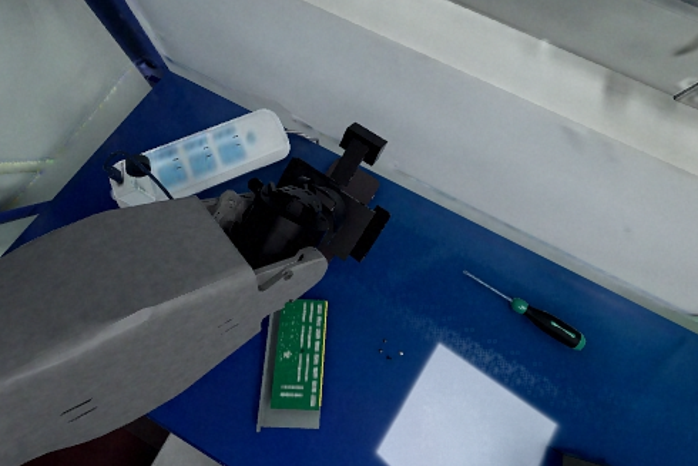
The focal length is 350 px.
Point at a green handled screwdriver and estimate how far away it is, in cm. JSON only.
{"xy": [576, 339], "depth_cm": 43.3}
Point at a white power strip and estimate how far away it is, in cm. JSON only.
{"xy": [262, 134], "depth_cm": 49.9}
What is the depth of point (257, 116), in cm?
50.9
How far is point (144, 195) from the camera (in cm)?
42.7
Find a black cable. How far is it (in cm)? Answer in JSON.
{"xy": [136, 163], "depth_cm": 35.6}
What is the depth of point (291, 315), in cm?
43.2
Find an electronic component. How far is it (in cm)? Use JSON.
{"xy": [278, 402], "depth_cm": 39.8}
